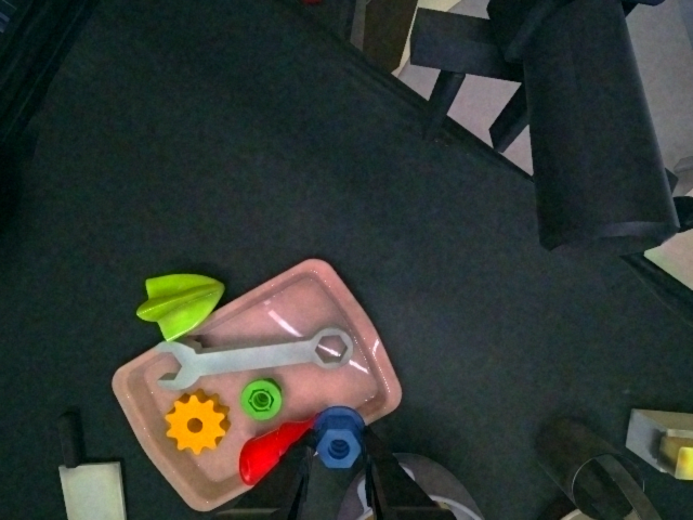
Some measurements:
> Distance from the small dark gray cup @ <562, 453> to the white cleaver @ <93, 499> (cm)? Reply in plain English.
Around 41.6 cm, point to point.
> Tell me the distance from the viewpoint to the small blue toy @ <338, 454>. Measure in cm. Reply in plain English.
Somewhere near 12.6 cm.
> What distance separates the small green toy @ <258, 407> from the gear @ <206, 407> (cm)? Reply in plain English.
About 4.6 cm apart.
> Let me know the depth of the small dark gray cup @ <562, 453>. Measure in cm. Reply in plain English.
17.0 cm from the camera.
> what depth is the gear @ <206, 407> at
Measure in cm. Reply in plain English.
The gear @ <206, 407> sits about 17.8 cm away.
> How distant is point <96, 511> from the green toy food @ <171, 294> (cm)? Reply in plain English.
I'd say 23.1 cm.
